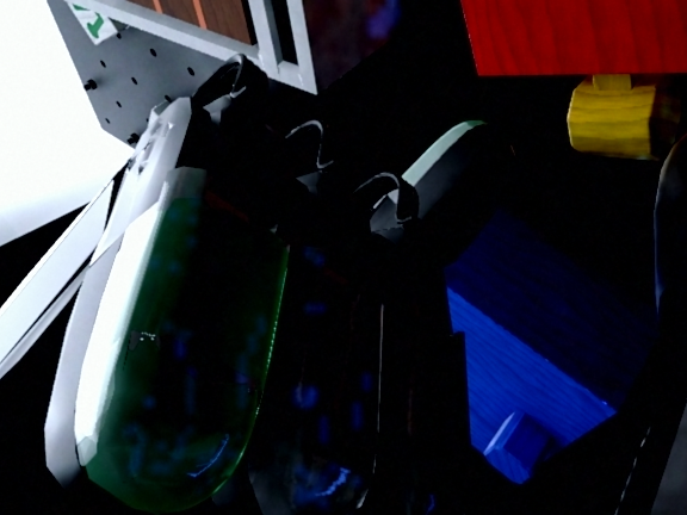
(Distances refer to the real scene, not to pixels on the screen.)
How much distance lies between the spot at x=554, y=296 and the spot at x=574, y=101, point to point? A string stretched from the spot at x=554, y=296 to the spot at x=574, y=101 would measure 10.2 centimeters.
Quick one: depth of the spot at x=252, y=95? By my estimate, the spot at x=252, y=95 is 8.4 centimeters from the camera.
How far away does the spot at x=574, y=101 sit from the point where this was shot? By my estimate, the spot at x=574, y=101 is 13.1 centimeters from the camera.
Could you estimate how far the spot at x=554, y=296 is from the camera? The camera sees the spot at x=554, y=296 at a depth of 21.8 centimeters.
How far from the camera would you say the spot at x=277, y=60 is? In this image, the depth of the spot at x=277, y=60 is roughly 19.7 centimeters.
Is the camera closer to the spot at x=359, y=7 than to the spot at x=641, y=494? No.
